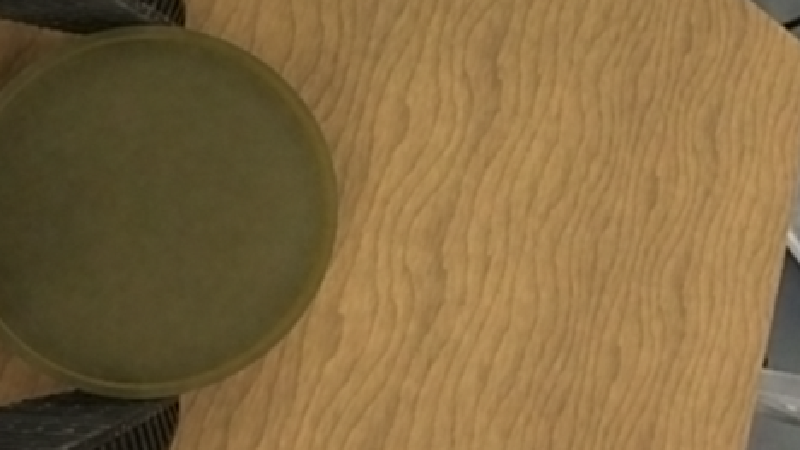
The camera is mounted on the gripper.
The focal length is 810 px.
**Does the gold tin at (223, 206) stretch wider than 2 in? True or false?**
True

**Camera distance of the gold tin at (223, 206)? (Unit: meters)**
0.173 m

